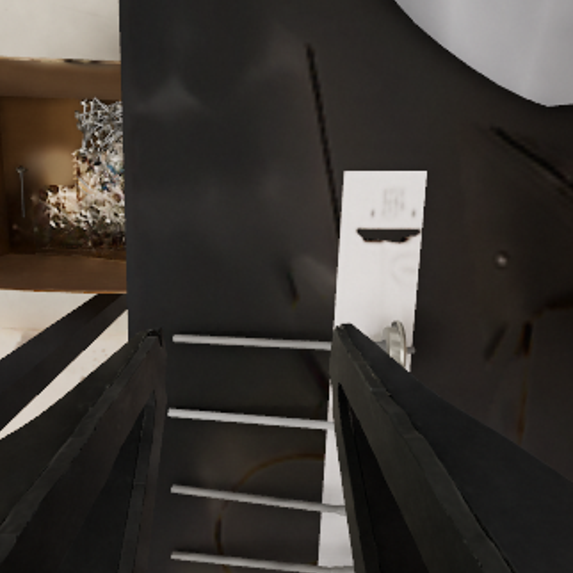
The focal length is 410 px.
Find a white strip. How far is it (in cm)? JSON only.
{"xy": [362, 298], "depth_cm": 24.2}
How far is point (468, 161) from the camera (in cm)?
22.8
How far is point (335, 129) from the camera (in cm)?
22.5
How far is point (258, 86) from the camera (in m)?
0.220
